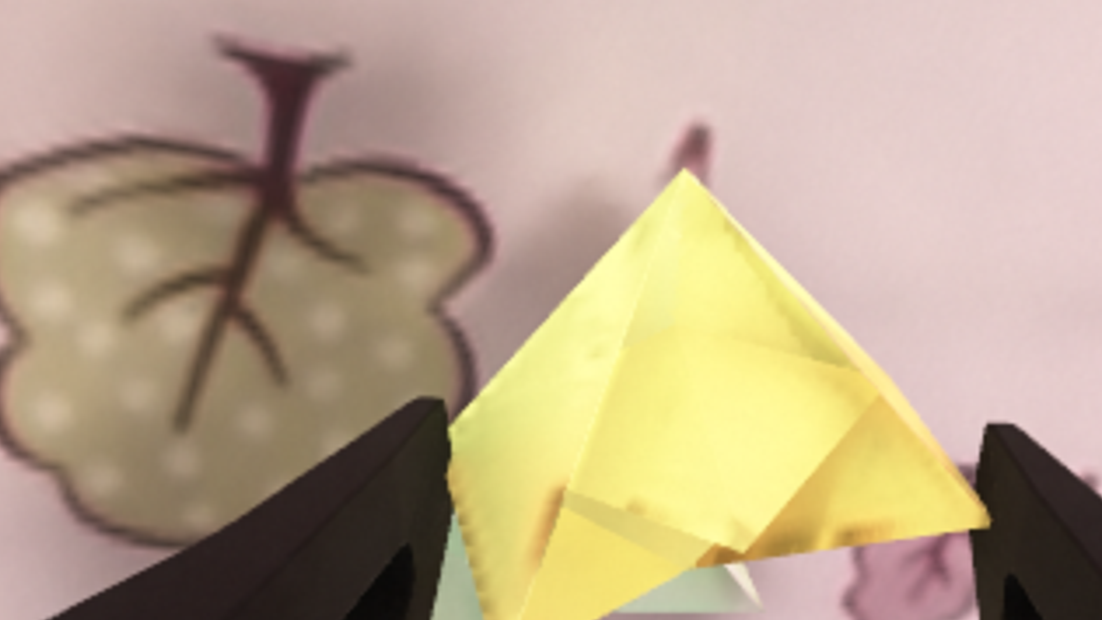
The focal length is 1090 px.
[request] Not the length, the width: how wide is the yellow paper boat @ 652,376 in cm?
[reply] roughly 4.4 centimetres
